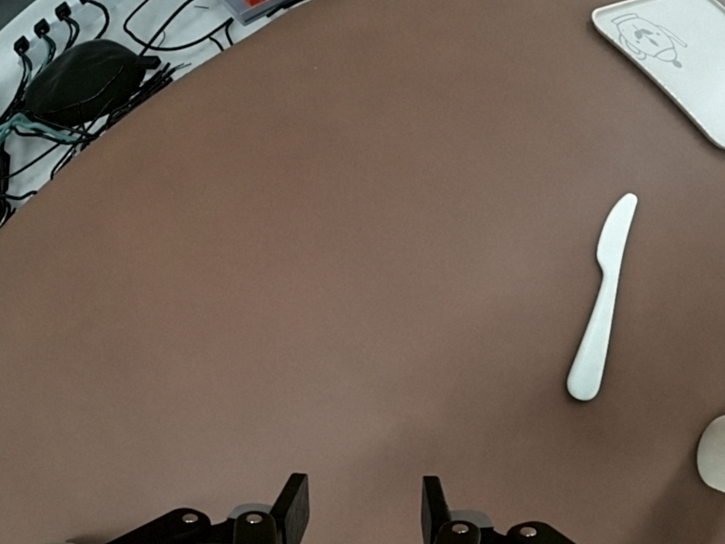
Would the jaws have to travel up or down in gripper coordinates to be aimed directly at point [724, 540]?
down
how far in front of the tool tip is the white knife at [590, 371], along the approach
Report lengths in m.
0.105 metres
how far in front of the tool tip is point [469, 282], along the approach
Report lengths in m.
0.134 metres
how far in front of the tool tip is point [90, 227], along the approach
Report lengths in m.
0.163 metres
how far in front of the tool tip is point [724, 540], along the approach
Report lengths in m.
0.066 metres
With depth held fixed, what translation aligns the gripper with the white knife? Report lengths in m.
right: 0.144 metres, up: 0.027 metres
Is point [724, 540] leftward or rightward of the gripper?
right
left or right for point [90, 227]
left
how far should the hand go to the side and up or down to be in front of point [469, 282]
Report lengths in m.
right: 0.065 metres, up: 0.089 metres
